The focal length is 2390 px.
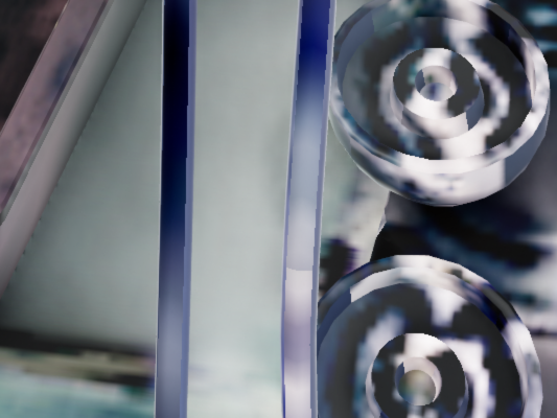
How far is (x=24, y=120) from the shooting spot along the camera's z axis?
1.610 feet

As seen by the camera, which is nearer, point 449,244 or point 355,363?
point 355,363

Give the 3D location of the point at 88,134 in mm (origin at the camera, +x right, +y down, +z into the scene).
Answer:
(-45, -18, 560)

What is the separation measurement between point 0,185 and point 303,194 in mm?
146

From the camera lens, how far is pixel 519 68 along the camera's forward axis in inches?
21.12

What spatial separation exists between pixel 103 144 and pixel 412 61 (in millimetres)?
77

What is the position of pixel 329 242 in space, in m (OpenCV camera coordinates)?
(0.012, 0.008, 0.540)

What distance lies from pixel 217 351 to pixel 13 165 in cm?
7.0

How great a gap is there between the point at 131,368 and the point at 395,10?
102 mm

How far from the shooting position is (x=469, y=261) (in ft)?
1.743

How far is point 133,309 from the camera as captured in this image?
1.743 ft

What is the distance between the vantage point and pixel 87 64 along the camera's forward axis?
1.715 ft

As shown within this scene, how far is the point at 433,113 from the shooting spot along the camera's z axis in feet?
1.727

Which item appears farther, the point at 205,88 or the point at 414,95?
the point at 205,88

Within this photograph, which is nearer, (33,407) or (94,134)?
(33,407)

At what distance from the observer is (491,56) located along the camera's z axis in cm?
54.0

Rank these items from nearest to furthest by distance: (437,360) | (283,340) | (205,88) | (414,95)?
(283,340) < (437,360) < (414,95) < (205,88)

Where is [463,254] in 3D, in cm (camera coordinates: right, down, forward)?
(4.1, 1.0, 53.2)

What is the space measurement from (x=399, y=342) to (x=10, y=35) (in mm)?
137

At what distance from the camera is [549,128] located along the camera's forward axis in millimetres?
551

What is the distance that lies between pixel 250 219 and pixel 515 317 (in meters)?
0.077

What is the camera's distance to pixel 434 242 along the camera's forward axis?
53.4 cm

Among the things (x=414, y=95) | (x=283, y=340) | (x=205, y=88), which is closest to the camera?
(x=283, y=340)
